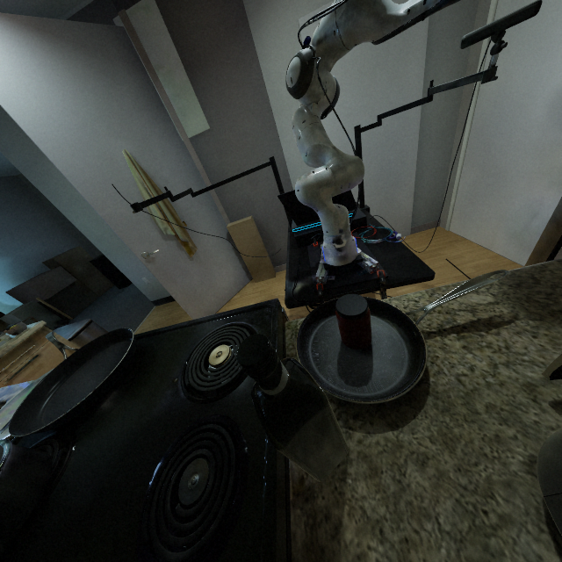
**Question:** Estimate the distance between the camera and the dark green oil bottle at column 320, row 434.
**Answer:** 21.1 centimetres.

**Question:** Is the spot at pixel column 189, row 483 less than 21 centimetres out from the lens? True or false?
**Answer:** False.

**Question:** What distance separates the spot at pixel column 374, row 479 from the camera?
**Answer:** 27.7 centimetres.

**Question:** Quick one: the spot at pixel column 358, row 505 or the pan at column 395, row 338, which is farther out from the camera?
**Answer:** The pan at column 395, row 338.

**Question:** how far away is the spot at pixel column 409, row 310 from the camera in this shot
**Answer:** 47.8 centimetres.

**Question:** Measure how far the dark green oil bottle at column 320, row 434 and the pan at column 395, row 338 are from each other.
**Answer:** 31.6 centimetres.

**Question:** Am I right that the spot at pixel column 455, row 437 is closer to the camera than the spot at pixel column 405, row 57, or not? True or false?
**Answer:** True.

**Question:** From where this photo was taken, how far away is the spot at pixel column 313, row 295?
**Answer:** 80.9 centimetres.

